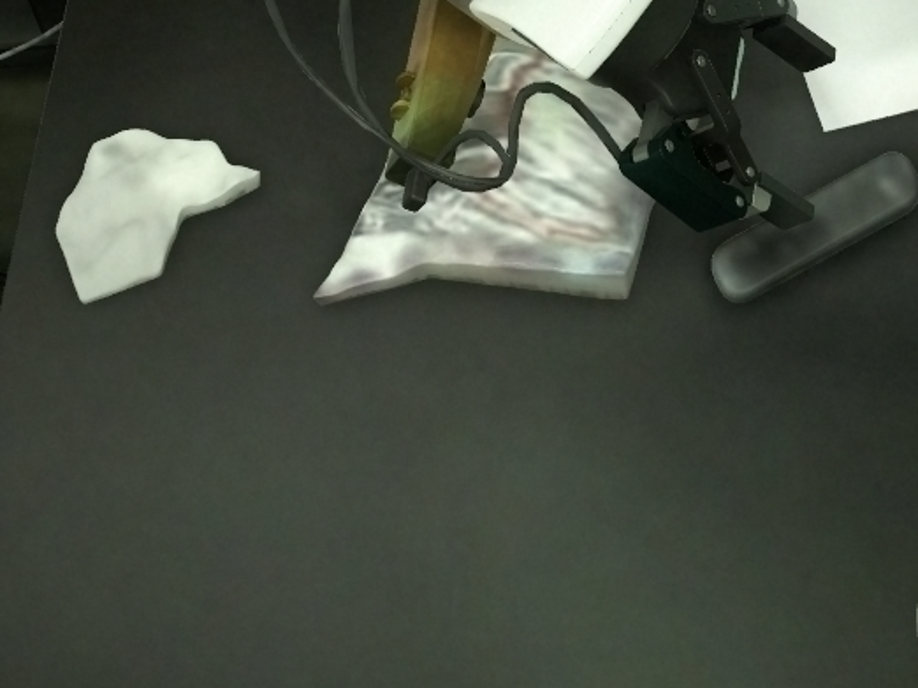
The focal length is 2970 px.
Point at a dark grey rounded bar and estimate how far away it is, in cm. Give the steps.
Pixel: (788, 252)
Endpoints: (715, 282), (916, 172)
Apparent size = √((916 − 715)² + (282 − 172)²) = 229 px
Actual size ≈ 11.6 cm
Depth = focal length × actual size / apparent size = 2970 × 11.6 / 229 = 150.4 cm
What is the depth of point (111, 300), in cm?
148.0
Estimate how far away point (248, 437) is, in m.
1.440
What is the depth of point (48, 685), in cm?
138.5
